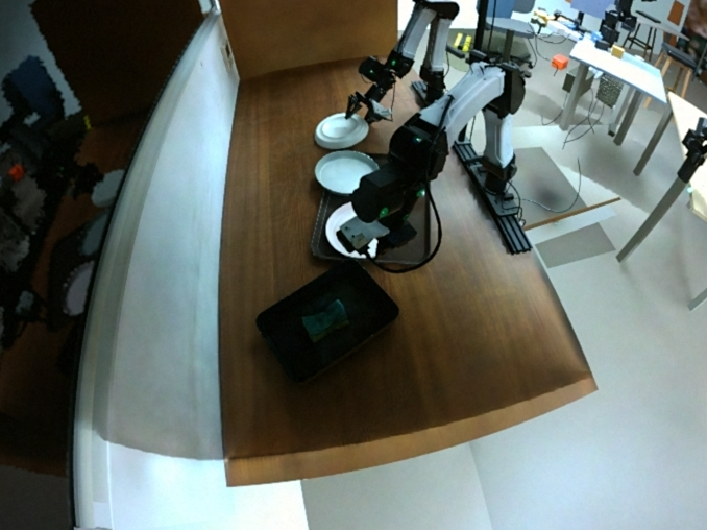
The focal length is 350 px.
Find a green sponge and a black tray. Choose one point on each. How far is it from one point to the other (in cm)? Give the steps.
Green sponge: pixel (330, 322), depth ~ 74.4 cm
Black tray: pixel (370, 321), depth ~ 75.9 cm
Difference in the image plane ~ 8.7 cm
Depth difference = 75.9 - 74.4 = 1.5 cm
Total distance = sqrt(difference in the image plane**2 + depth difference**2) = sqrt(8.7**2 + 1.5**2) = 8.8 cm
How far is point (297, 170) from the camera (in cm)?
105.5
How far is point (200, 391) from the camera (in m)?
0.60
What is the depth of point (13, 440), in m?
0.19
